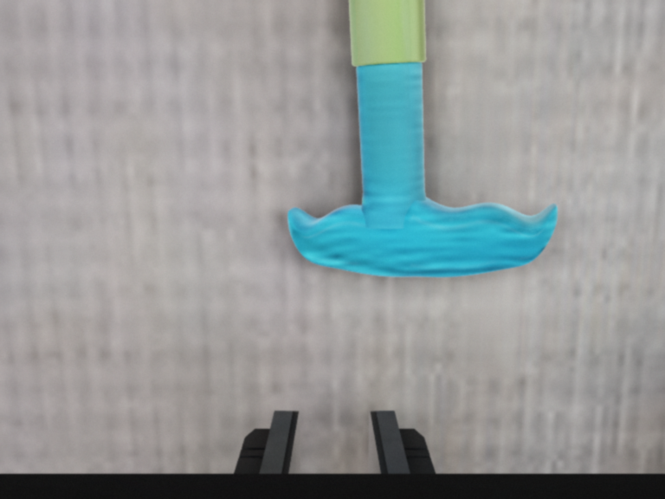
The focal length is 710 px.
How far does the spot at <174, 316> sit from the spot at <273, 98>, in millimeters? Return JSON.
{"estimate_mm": 77}
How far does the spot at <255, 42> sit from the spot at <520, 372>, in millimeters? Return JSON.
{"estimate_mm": 135}
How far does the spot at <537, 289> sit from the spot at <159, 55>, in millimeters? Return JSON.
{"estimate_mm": 138}
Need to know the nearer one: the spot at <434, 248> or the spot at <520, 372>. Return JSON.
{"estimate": "spot at <434, 248>"}
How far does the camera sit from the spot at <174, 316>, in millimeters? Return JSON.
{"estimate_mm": 229}
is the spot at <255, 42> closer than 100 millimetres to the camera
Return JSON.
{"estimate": false}
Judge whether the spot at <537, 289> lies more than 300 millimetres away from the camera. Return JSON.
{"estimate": false}
